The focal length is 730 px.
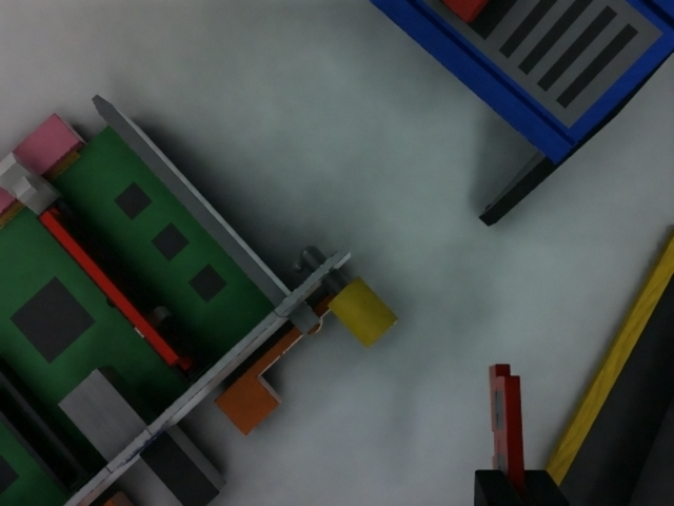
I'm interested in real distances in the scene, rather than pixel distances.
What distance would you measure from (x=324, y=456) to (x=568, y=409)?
3.51 inches

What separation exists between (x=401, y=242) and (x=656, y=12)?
0.128 m

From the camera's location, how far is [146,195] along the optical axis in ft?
0.857

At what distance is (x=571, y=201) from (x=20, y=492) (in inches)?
8.69

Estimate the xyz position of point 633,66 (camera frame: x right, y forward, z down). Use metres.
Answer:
(0.066, 0.163, -0.041)

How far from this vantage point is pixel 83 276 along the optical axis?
26.0 centimetres

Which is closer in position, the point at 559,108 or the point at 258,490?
the point at 559,108

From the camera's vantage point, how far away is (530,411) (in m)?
0.264

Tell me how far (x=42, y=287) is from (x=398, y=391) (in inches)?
5.20

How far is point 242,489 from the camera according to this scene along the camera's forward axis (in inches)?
10.36

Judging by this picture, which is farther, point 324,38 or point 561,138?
point 324,38

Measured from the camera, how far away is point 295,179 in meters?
0.269

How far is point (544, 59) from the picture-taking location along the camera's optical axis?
17.1 centimetres

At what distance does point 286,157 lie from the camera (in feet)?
0.885

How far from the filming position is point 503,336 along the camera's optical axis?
0.870ft

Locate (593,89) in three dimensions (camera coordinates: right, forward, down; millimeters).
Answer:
(59, 169, -38)

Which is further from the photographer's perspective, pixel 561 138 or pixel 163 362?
pixel 163 362
